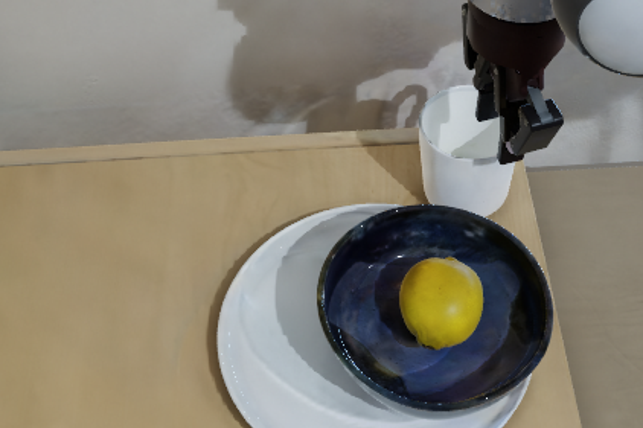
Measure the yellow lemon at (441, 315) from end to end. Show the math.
Physical size ≈ 7.1 cm
Edges: (441, 258), (441, 348)
Apparent size = 348 − 258 = 90 px
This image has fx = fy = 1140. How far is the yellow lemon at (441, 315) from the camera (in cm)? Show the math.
Distance = focal length × physical size ÷ apparent size = 1140 × 7.1 ÷ 90 = 89.9 cm
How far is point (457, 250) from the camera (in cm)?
97.8
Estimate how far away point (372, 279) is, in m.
0.97
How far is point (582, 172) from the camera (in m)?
1.14
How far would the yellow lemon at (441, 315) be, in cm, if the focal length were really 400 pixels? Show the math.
Distance = focal length × physical size ÷ apparent size = 400 × 7.1 ÷ 90 = 31.6 cm
